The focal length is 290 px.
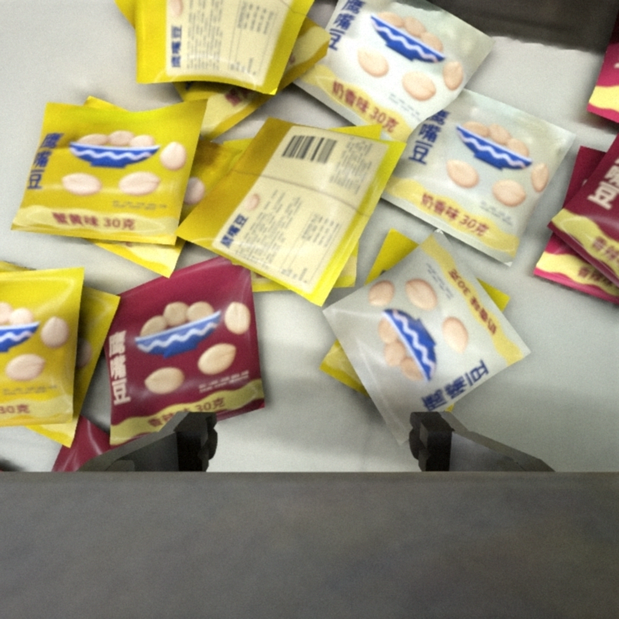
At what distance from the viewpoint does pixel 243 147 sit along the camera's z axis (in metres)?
0.207

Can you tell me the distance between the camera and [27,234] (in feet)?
0.701

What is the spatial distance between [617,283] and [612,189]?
60 mm

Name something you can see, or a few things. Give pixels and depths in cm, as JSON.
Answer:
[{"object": "yellow packet", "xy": [298, 216], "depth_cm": 18.3}, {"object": "white packet", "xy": [420, 313], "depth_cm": 18.0}]

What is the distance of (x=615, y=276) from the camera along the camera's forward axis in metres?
0.189

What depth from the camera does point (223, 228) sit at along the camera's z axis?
18.0 cm

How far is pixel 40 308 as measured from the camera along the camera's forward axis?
18.2 centimetres

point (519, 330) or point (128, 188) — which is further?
point (519, 330)

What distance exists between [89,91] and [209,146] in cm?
10.1

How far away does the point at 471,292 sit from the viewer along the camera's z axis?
18.9 centimetres

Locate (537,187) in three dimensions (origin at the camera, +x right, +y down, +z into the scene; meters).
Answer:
(0.157, -0.084, 0.200)

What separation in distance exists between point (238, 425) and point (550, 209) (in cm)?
28.1

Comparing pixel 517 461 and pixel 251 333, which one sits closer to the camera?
pixel 517 461

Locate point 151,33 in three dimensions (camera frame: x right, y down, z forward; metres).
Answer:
(-0.104, -0.181, 0.190)

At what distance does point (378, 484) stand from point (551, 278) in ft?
0.731

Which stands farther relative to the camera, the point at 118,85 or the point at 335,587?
the point at 118,85

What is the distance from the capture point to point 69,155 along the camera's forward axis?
18.0 centimetres

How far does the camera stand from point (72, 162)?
0.587 feet
